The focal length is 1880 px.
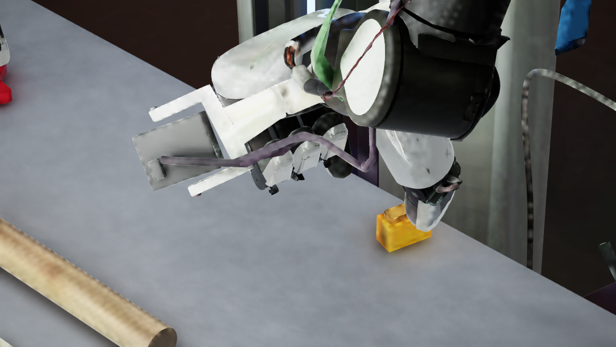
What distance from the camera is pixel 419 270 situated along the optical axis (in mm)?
1184

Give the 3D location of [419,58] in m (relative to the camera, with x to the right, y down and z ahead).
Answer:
(0.053, -0.055, 0.902)

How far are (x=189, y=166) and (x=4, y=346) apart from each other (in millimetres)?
194

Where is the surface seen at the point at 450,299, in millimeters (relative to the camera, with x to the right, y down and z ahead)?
(88, 78, 1162)

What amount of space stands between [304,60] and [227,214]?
9.01 inches

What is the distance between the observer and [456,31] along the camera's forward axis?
89.9 centimetres

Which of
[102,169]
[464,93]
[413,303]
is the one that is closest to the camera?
[464,93]

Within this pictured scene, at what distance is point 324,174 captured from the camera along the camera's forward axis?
1.265m

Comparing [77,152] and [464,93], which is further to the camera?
[77,152]

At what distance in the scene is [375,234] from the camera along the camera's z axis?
121.3 centimetres

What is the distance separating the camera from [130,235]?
1.214 meters

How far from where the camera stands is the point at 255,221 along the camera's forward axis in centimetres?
122.5

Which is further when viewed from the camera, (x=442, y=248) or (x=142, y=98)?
(x=142, y=98)

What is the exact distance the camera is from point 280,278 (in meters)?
1.179

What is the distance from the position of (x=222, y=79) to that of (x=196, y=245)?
0.523 feet

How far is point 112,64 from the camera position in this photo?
1.373 meters

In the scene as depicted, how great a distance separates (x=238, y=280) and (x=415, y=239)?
0.385ft

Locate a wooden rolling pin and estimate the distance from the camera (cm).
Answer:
(100,305), 112.2 cm
